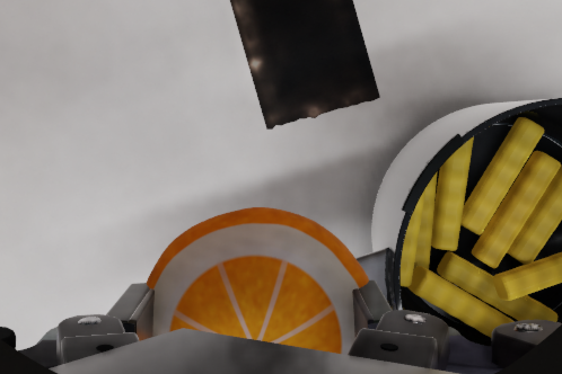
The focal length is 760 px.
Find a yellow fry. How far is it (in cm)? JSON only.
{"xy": [539, 175], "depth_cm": 31.0}
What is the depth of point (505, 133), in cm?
32.0
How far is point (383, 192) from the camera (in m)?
0.30
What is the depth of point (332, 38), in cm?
32.0
